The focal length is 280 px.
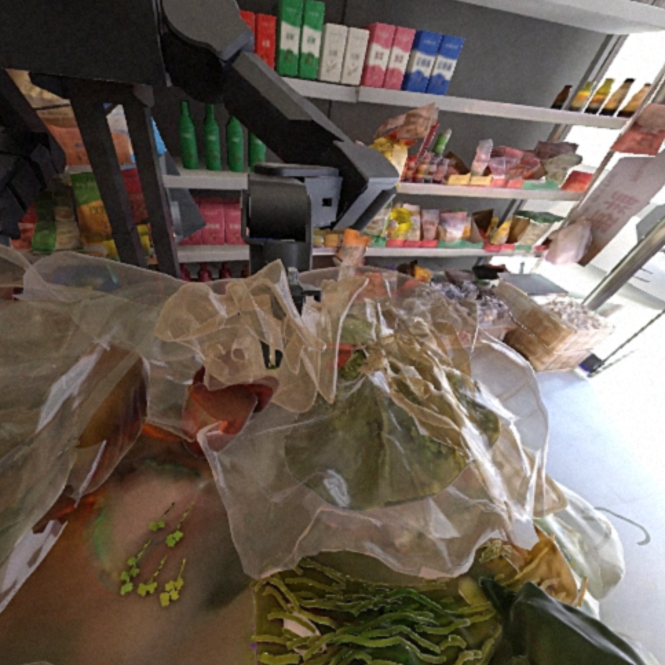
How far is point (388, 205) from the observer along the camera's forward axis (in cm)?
153.1

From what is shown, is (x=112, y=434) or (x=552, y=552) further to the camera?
(x=552, y=552)

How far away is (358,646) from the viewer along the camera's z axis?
0.283m

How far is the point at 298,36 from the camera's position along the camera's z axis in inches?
44.78

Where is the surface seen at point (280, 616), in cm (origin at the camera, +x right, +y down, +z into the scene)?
(-6.3, 30.2, 28.5)

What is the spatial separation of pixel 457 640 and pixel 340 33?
173.9 cm

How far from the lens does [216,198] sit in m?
1.523

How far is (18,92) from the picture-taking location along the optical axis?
19.31 inches

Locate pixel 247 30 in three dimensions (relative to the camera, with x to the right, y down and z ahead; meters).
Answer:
(-0.148, -0.476, 0.447)

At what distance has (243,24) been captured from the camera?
1.458 ft

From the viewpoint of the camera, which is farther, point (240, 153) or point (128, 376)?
point (240, 153)

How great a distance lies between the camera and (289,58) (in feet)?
3.827

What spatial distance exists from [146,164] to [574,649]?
38.38 inches

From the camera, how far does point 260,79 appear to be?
1.506ft

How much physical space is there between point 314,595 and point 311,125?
669mm

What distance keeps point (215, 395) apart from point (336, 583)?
0.268 meters

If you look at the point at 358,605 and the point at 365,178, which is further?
the point at 365,178
